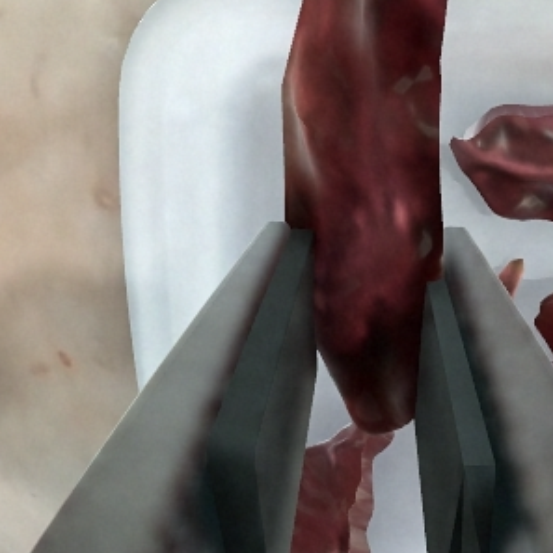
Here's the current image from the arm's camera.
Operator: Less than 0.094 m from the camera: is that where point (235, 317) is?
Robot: yes
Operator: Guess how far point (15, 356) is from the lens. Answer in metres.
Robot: roughly 0.156 m
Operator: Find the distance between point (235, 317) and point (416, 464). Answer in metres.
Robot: roughly 0.112 m
